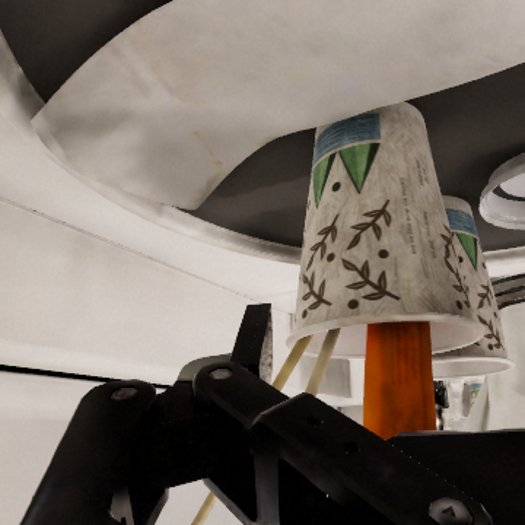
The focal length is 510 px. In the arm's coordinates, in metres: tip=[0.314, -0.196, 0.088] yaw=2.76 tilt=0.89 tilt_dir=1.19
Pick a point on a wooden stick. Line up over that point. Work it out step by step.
Wooden stick: at (331, 336)
Where the gripper would land: (386, 94)
Error right in the picture ≈ -0.022 m
Error up in the picture ≈ -0.044 m
Picture right, in the arm's axes = (cos(yaw), sin(yaw)) = (cos(2.76), sin(2.76)) = (-0.928, 0.372)
Picture up, in the arm's axes = (-sin(yaw), cos(yaw)) = (-0.372, -0.928)
Move = error right · picture right + error up · picture up = -0.022 · (-0.928, 0.372) + (-0.044) · (-0.372, -0.928) = (0.037, 0.033) m
Goal = tip + move = (0.314, -0.196) + (0.037, 0.033) = (0.351, -0.163) m
Distance to move = √(0.037² + 0.033²) = 0.050 m
Lined up before moving (within 0.02 m)? 0.050 ≥ 0.02, so no
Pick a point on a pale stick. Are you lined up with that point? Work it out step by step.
Pale stick: at (280, 375)
Where the gripper would land: (386, 94)
Error right in the picture ≈ -0.044 m
Error up in the picture ≈ -0.054 m
Picture right, in the arm's axes = (cos(yaw), sin(yaw)) = (cos(2.76), sin(2.76)) = (-0.928, 0.372)
Picture up, in the arm's axes = (-sin(yaw), cos(yaw)) = (-0.372, -0.928)
Move = error right · picture right + error up · picture up = -0.044 · (-0.928, 0.372) + (-0.054) · (-0.372, -0.928) = (0.061, 0.034) m
Goal = tip + move = (0.314, -0.196) + (0.061, 0.034) = (0.375, -0.162) m
Distance to move = √(0.061² + 0.034²) = 0.070 m
Lined up (within 0.02 m)? 0.070 ≥ 0.02, so no
